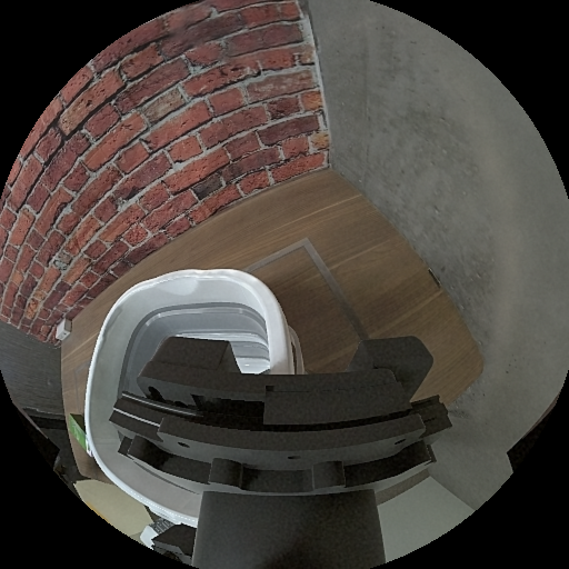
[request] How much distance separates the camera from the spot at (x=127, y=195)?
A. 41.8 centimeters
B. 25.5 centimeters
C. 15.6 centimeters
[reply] A. 41.8 centimeters
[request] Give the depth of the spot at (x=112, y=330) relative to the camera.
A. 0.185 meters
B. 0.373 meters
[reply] A. 0.185 meters
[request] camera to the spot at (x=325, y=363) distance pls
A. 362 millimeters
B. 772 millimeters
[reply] A. 362 millimeters
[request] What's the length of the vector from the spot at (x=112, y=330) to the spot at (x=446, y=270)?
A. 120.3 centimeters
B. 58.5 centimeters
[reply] B. 58.5 centimeters
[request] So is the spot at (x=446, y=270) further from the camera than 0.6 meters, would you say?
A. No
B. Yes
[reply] A. No
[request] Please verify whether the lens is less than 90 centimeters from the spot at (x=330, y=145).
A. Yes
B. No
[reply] A. Yes
